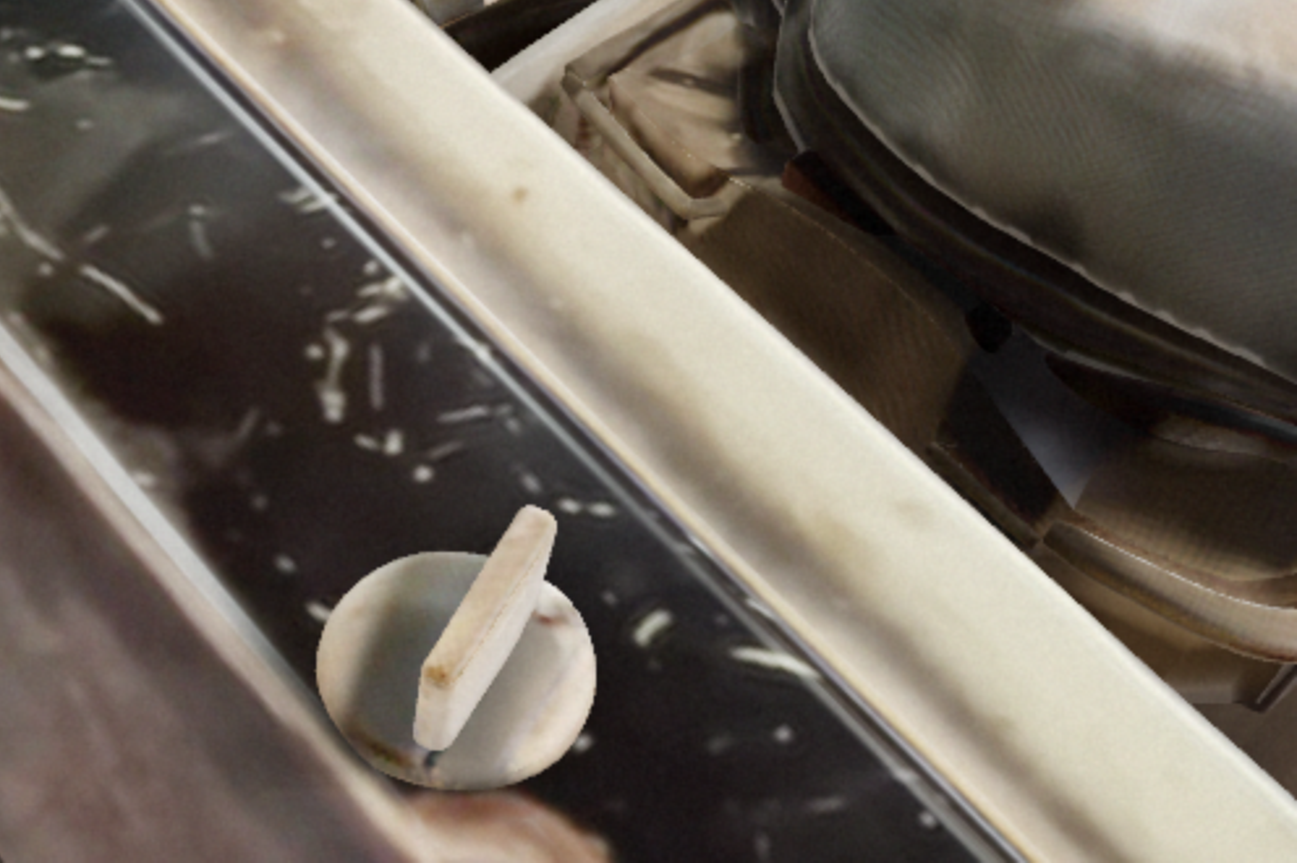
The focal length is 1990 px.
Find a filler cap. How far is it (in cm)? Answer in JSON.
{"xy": [505, 699], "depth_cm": 20.9}
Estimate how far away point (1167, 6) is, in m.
0.374
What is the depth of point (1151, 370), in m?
0.411
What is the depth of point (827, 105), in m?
0.449
